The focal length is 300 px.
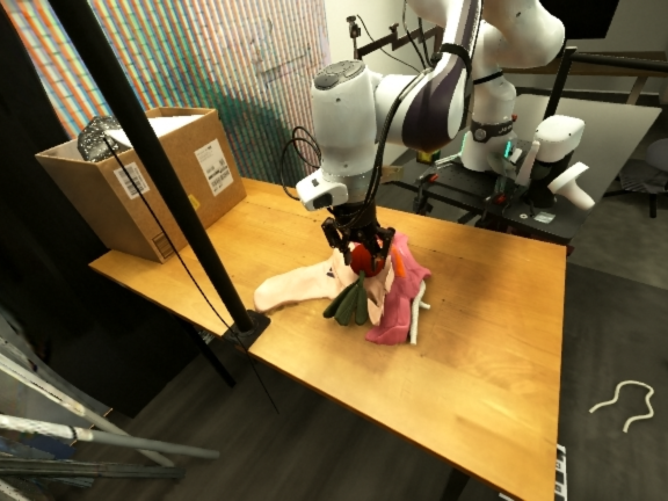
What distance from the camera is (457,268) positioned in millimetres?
740

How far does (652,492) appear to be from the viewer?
1.026m

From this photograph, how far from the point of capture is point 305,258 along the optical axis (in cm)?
83.9

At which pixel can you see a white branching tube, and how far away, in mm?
(413, 319), 619 mm

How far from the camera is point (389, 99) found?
16.46 inches

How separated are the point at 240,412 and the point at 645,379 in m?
1.820

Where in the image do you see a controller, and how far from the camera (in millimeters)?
[560, 186], 736 millimeters

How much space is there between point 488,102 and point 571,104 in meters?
0.982

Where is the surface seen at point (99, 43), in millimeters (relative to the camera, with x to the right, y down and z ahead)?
(-249, -219, 328)

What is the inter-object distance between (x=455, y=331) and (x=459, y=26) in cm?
51.7

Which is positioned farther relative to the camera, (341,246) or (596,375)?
(596,375)

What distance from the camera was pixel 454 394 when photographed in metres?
0.519

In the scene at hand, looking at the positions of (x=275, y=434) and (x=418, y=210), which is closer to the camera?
(x=418, y=210)

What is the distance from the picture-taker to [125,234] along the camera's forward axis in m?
0.866

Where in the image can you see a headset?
(559,142)

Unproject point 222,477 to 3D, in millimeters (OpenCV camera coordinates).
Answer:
(-450, 917, 1235)

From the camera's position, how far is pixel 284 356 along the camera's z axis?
618mm

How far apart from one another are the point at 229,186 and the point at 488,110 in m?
0.845

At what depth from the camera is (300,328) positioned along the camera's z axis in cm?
66.4

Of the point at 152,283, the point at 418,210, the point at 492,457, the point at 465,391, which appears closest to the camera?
the point at 492,457
